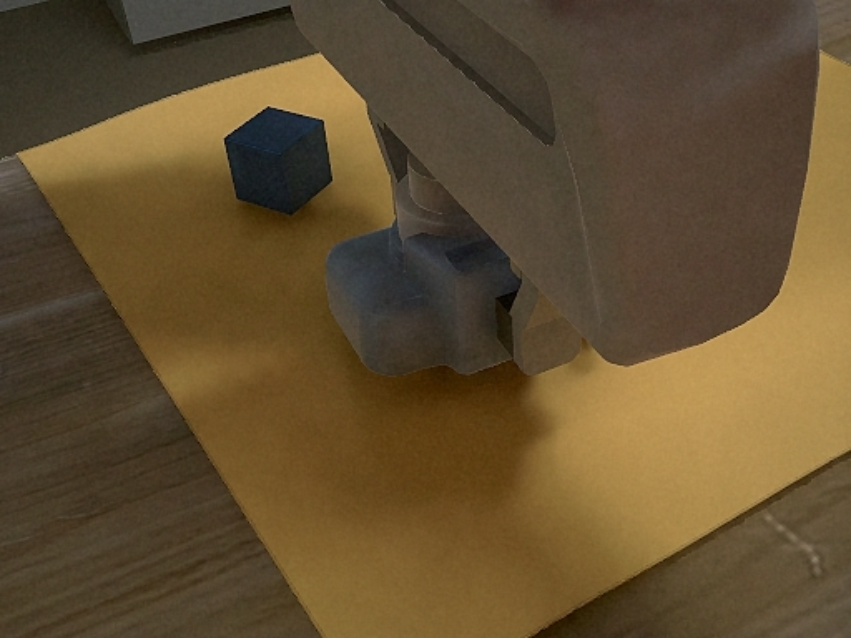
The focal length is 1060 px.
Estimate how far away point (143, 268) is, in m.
0.360
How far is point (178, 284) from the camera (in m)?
0.352
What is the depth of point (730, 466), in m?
0.272
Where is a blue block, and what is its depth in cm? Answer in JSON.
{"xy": [278, 153], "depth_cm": 36.1}
